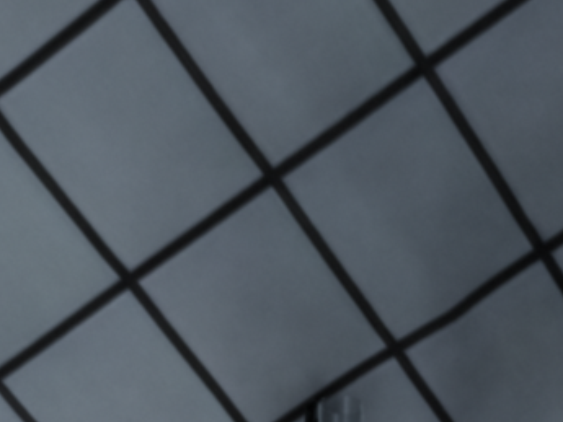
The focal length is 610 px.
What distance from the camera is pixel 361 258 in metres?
0.13

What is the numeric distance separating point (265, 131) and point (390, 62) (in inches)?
1.14

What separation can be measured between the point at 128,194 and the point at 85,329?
0.106ft

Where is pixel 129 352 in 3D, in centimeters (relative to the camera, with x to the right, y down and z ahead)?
(-3.4, 3.2, 13.6)

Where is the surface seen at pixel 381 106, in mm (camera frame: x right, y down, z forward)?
(21, -21, 126)

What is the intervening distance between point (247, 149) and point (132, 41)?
3.1cm

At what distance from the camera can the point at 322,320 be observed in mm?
133

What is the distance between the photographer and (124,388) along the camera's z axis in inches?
5.39

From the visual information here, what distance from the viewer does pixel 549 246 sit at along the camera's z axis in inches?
5.07

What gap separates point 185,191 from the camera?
0.428 feet

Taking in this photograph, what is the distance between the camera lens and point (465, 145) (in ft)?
0.41

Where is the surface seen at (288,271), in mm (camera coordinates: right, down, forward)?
(2, 13, 132)

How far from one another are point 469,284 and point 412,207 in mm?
21

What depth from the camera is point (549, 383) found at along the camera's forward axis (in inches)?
5.19

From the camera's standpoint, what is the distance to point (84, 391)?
137 mm

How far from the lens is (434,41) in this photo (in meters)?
0.12
